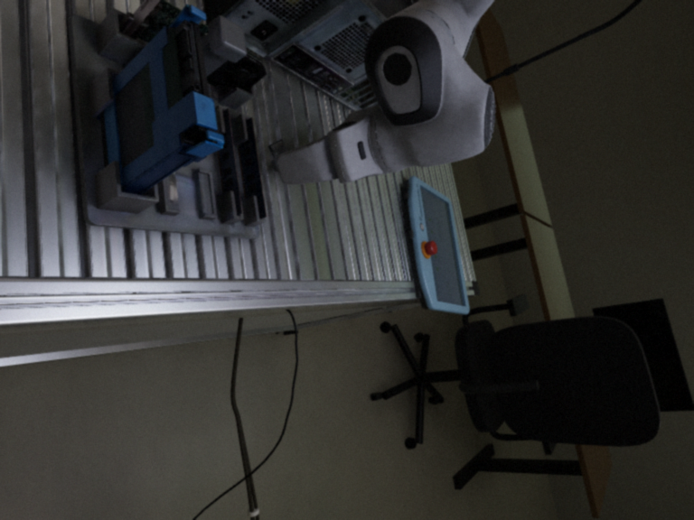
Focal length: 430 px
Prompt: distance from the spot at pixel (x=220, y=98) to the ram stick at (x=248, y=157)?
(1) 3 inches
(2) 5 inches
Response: 1

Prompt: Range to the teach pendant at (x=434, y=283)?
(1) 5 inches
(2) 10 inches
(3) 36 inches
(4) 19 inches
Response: 3

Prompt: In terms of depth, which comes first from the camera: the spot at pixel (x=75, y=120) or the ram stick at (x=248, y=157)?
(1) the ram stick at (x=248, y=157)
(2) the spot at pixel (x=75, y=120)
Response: 2

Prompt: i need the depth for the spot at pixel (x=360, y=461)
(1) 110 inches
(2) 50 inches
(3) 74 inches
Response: 3

